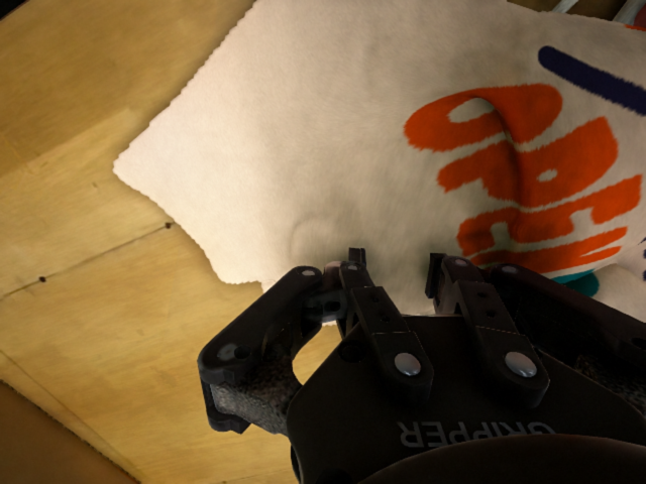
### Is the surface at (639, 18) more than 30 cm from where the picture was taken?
Nope

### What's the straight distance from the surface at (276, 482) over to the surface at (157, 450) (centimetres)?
14.1

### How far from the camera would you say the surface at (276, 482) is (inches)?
13.5

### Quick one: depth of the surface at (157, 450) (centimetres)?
32.9

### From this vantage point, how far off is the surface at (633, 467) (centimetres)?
3.4

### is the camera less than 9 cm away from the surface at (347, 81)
Nope

